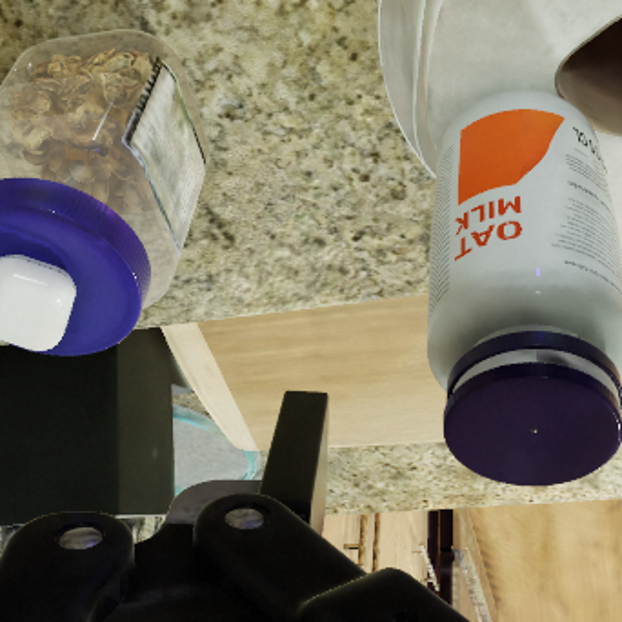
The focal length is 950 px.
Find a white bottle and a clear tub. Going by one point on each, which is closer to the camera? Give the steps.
White bottle: at (530, 155), depth: about 24.2 cm
Clear tub: at (71, 102), depth: about 52.3 cm
Comparison: 24.2 < 52.3
Answer: white bottle
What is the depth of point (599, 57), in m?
0.308
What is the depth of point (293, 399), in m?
0.152
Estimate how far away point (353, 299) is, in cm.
72.9
